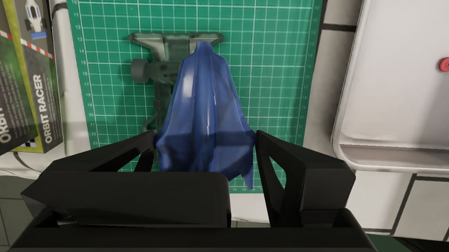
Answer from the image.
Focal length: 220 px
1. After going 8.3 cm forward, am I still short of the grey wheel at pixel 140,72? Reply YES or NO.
NO
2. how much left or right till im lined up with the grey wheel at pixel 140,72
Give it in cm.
5.6 to the left
